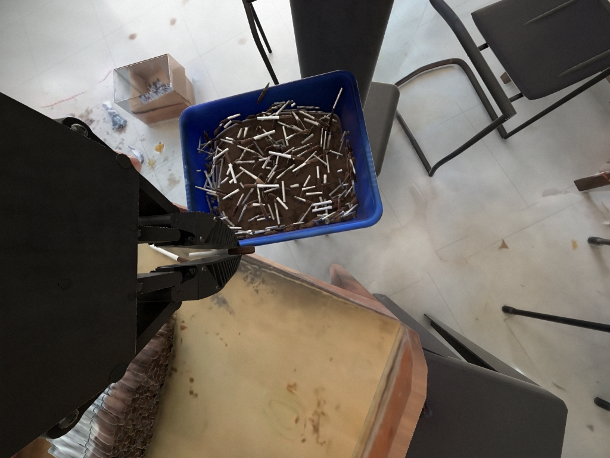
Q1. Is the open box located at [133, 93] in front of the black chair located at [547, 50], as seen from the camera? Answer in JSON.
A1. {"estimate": false}

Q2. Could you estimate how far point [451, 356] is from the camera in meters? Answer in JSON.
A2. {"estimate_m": 0.487}

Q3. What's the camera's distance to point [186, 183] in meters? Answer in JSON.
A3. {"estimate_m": 0.335}

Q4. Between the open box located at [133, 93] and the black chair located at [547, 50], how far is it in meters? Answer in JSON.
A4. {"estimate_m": 1.953}

